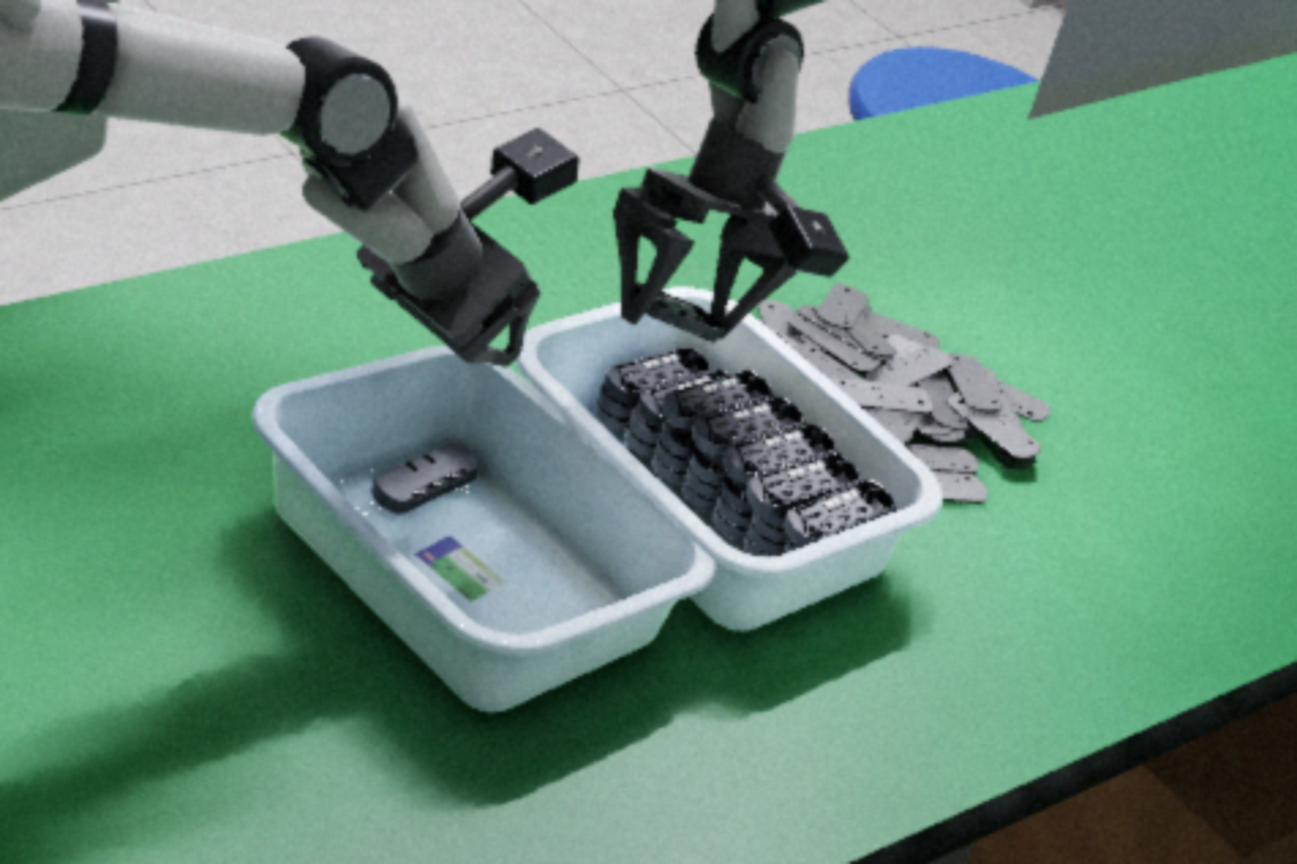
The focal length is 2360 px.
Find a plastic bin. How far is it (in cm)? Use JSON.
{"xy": [519, 541], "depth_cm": 164.2}
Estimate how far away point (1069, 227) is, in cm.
213.3
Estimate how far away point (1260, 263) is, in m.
2.152
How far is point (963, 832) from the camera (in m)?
1.547
